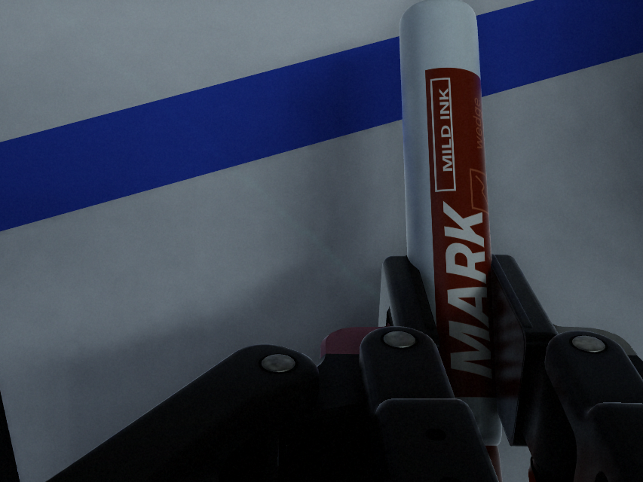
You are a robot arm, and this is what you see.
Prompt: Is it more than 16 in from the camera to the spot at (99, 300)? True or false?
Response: false

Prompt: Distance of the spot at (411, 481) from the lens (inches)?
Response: Around 3.5 in.

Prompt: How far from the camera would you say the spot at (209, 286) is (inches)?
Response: It's 7.6 in away.

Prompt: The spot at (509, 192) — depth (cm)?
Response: Somewhere near 20.4 cm.

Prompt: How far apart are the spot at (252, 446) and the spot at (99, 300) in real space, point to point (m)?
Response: I'd say 0.084 m.

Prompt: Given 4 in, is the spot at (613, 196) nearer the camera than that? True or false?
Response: false

